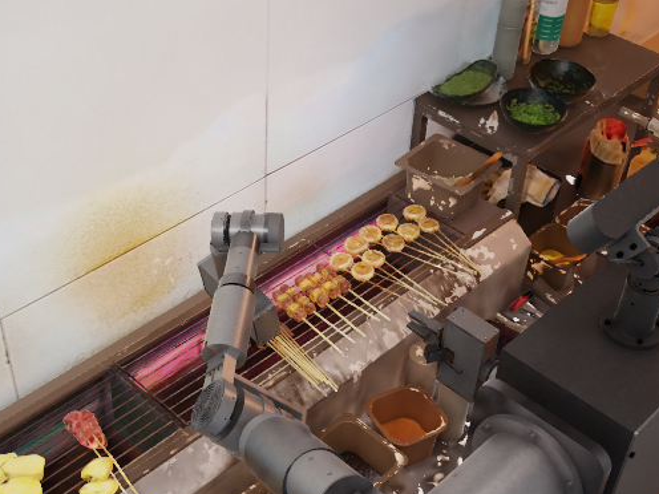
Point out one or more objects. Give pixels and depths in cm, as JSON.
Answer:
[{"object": "round food skewer", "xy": [413, 231], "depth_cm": 205.4}, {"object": "green herb bowl", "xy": [510, 98], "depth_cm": 221.1}, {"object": "rectangular container", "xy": [428, 166], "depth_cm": 222.8}, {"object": "orange sauce tub", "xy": [403, 405], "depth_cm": 194.6}, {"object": "yellow pineapple skewer", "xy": [17, 489], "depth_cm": 151.0}]

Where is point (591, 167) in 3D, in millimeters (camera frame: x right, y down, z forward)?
(647, -195, 2530)

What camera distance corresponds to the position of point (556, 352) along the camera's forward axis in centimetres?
113.0

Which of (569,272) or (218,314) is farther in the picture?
(569,272)

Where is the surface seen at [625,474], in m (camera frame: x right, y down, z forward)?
(0.317, 0.244, 1.098)

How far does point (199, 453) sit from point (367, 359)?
0.379 m

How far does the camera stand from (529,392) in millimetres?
1129

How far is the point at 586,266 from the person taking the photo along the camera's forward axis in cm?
225.6

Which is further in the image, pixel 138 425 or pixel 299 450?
pixel 138 425

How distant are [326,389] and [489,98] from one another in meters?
0.814

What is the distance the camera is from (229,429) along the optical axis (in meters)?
1.275

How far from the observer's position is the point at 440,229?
2134mm

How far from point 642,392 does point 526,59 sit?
1.436 m

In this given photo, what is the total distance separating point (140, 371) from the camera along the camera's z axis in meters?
1.831

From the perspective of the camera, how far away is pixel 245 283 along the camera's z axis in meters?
1.407

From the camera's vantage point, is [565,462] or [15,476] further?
[15,476]

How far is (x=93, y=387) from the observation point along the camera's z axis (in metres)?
1.712

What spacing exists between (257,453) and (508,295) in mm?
1153
